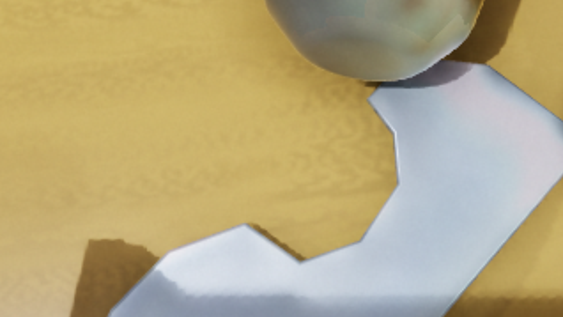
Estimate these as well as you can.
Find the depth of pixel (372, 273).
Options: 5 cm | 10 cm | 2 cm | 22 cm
10 cm

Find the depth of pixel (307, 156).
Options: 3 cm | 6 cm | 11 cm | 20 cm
11 cm

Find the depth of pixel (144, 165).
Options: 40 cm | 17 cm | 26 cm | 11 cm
11 cm

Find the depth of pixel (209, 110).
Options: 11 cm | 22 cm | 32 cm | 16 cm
11 cm

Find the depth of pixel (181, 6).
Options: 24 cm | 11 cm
11 cm

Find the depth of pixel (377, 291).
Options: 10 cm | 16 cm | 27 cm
10 cm

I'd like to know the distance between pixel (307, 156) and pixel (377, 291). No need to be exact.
2 cm

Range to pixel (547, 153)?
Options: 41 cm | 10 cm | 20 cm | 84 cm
10 cm

